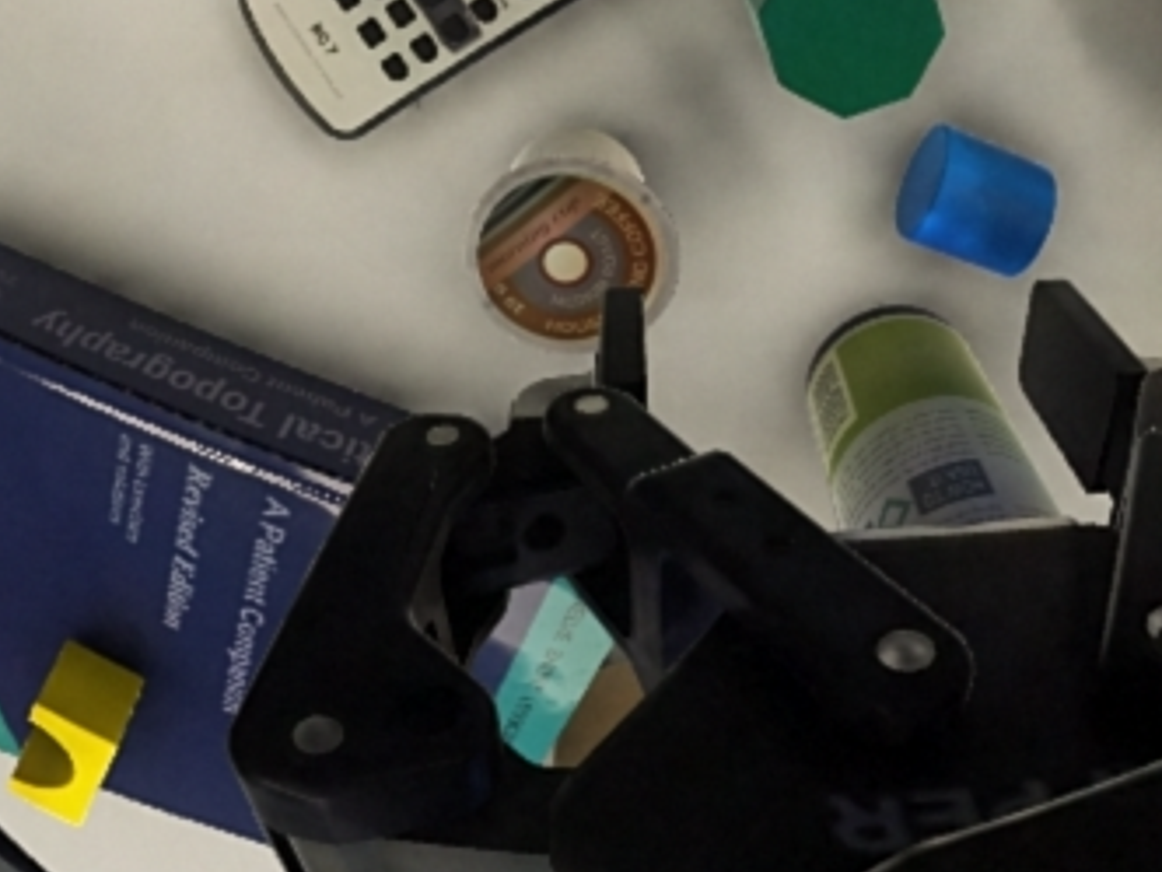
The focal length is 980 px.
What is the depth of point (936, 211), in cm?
23.1
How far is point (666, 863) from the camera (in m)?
0.07
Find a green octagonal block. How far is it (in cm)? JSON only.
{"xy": [859, 36], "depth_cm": 20.0}
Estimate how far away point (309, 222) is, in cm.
26.0
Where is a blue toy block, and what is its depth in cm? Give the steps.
Pixel: (1009, 190)
Edge pixels: (956, 258), (997, 147)
Size in the image = √((997 − 956)² + (258 − 147)²) = 118 px
Real size ≈ 3.0 cm
Depth = focal length × real size / size in the image = 980 × 3.0 / 118 = 24.9 cm
